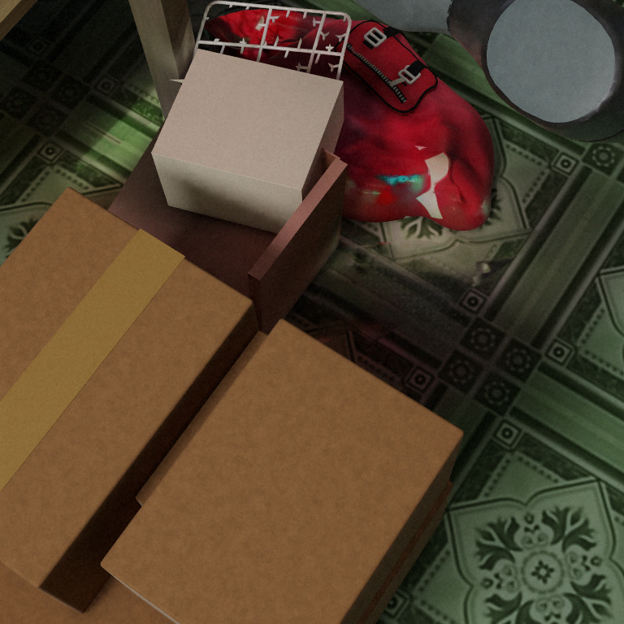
distance from camera to the plain carton at (269, 155)	109.6 centimetres
camera-to-spot at pixel (98, 111) distance	137.8 centimetres
the spot at pixel (184, 266) distance from the plain carton at (269, 155)	21.0 centimetres
the spot at pixel (98, 111) distance from the spot at pixel (448, 277)	47.8 centimetres
the spot at pixel (383, 621) z distance from camera	113.2 centimetres
